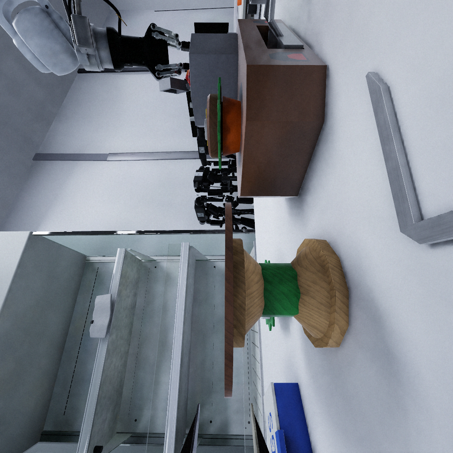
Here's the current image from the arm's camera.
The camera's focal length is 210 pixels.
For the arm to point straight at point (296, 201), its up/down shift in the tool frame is 72 millimeters up.
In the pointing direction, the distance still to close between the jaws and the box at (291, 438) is 86 millimeters.
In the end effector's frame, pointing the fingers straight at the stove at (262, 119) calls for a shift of 33 millimeters to the right and 154 millimeters up.
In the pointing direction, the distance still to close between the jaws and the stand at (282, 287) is 86 millimeters.
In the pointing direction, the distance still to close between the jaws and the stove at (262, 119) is 136 millimeters.
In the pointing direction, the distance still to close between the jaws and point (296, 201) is 197 millimeters.
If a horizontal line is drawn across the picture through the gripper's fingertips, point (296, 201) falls above it.
